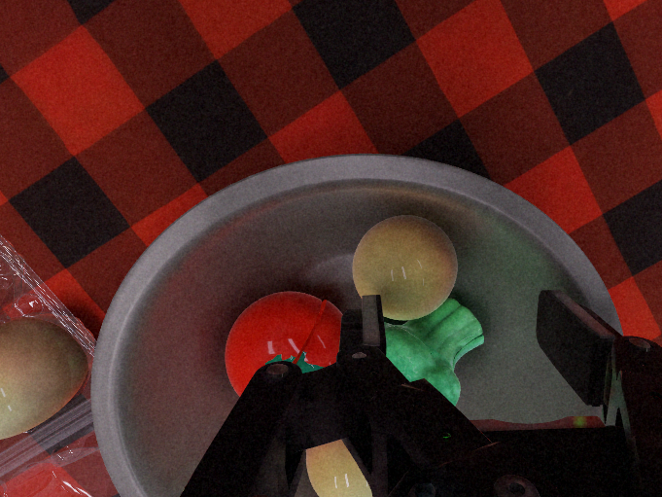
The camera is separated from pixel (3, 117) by 22.0 centimetres.
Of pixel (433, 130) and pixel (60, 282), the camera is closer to pixel (433, 130).
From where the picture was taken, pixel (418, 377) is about 19.8 centimetres away.
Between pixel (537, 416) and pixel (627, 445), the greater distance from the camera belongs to pixel (537, 416).
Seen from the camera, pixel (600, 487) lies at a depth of 7.7 centimetres.
